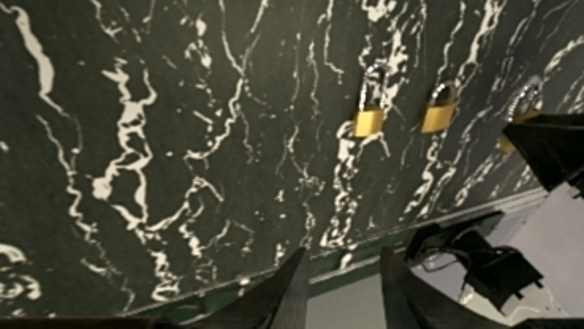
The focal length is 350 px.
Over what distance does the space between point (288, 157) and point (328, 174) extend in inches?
2.38

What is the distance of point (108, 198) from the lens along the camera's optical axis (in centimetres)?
30.5

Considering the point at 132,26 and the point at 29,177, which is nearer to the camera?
the point at 132,26

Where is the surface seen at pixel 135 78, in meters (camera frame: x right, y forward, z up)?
(-0.099, 0.255, 0.053)

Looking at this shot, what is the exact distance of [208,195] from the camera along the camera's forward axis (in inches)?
13.46

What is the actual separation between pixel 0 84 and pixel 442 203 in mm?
520

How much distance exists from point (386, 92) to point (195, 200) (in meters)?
0.209

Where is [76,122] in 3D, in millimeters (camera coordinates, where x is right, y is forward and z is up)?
(-139, 259, 24)

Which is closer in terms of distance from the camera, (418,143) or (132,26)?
(132,26)

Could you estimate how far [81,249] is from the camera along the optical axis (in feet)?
1.073

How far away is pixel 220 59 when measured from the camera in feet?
0.876

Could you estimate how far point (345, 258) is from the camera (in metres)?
0.533

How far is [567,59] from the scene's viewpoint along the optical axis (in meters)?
0.420

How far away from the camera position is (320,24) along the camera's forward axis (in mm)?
277

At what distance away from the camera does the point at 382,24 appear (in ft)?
0.971

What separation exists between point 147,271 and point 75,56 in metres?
0.226

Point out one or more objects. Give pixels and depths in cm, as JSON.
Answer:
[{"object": "brass padlock", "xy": [431, 121], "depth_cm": 37.5}]
